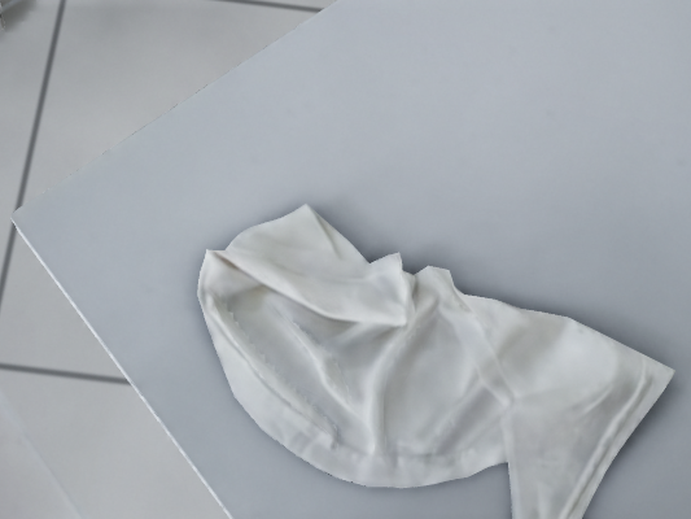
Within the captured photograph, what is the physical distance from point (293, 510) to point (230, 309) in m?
0.121

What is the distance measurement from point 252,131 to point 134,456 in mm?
741

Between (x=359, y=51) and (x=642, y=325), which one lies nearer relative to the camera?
(x=642, y=325)

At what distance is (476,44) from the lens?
822 millimetres

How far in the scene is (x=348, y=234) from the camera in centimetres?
77.5

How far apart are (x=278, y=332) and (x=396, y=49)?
0.205 metres

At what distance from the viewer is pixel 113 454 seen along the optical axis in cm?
145.0

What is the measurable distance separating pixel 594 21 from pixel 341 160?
0.630 ft

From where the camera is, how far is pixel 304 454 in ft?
2.383

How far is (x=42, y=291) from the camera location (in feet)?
4.964

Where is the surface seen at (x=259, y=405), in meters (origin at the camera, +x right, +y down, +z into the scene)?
(-0.049, 0.083, 0.732)

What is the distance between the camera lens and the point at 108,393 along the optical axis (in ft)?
4.836

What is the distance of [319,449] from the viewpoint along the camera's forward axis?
0.723 m

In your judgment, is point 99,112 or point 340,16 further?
point 99,112

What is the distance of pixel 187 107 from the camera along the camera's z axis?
0.801 metres

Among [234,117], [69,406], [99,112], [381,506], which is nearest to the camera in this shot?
[381,506]

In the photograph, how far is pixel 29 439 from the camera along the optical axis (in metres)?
1.454

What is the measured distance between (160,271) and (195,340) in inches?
1.87

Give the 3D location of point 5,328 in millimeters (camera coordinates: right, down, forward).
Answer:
(-393, 80, 1496)

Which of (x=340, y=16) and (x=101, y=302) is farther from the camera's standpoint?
(x=340, y=16)

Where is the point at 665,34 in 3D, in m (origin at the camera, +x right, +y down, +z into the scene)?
(0.207, -0.145, 0.829)

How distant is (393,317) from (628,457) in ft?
0.516

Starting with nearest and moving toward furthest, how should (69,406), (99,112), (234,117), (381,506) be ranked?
(381,506)
(234,117)
(69,406)
(99,112)
